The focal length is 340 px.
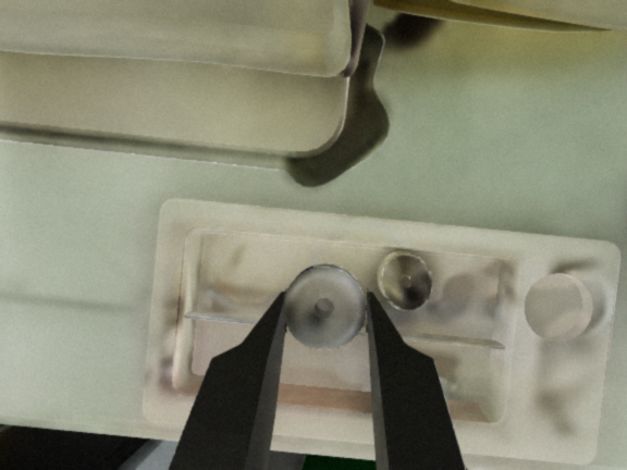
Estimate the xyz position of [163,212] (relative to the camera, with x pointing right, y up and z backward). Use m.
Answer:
(-0.059, 0.009, -0.138)

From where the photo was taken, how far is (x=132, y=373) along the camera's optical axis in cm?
14.1

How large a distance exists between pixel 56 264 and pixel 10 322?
3.0 centimetres

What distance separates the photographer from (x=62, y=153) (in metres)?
0.141

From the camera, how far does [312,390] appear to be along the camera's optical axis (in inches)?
5.76

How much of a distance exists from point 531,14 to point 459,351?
0.406 ft

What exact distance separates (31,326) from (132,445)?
36.0cm

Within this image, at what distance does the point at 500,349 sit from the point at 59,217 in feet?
0.621

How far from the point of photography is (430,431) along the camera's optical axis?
5.9 centimetres

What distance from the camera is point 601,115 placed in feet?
0.418

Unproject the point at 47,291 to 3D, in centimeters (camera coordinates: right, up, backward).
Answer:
(-10.6, -2.3, -14.3)

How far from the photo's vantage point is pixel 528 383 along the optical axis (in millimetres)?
130

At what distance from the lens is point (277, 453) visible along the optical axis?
62.4 centimetres

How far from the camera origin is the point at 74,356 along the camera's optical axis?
0.143 m
